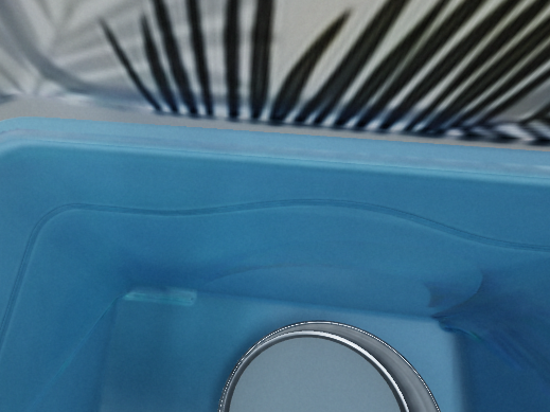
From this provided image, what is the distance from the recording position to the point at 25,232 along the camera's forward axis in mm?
145

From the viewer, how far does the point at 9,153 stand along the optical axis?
123mm

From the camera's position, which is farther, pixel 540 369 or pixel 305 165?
pixel 540 369

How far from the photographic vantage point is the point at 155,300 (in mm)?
263

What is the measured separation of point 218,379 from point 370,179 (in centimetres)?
19.5

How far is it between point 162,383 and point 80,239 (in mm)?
135

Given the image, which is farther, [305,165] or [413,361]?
[413,361]

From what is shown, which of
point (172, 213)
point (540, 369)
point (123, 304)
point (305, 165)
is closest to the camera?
point (305, 165)

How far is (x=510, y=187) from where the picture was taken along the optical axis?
5.76 inches

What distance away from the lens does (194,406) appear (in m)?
0.23

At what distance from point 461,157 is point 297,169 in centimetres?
5.8

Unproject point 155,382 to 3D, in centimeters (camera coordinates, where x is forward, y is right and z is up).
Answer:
(23.3, -9.6, -14.0)

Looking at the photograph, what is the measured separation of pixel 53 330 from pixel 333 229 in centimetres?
16.7

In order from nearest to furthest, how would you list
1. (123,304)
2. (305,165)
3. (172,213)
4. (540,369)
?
1. (305,165)
2. (172,213)
3. (540,369)
4. (123,304)

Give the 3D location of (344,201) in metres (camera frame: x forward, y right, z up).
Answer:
(0.155, 0.027, 0.000)

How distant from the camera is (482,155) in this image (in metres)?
0.14

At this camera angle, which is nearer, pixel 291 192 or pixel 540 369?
pixel 291 192

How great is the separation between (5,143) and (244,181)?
0.323ft

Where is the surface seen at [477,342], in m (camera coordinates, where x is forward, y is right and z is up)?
(0.272, 0.146, -0.105)

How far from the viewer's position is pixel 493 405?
0.809 ft

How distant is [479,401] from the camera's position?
0.26 meters

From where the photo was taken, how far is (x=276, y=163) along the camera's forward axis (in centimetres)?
13.4

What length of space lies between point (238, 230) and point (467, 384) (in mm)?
225
